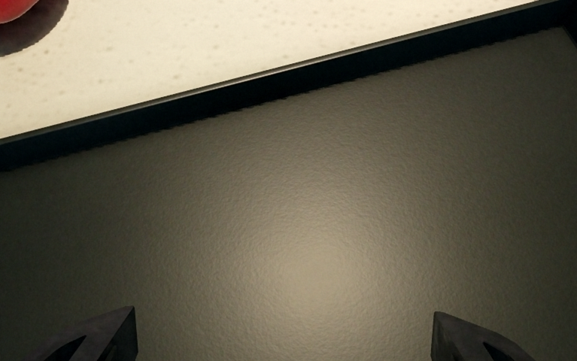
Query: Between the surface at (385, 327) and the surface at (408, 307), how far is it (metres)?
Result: Roughly 0.012 meters in a straight line.
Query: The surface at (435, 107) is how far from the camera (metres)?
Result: 0.258 meters, roughly.
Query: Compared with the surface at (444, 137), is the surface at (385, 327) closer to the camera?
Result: Yes.
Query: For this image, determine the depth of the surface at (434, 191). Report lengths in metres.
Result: It's roughly 0.238 meters from the lens.
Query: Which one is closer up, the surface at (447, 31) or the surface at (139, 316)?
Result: Closer: the surface at (139, 316)
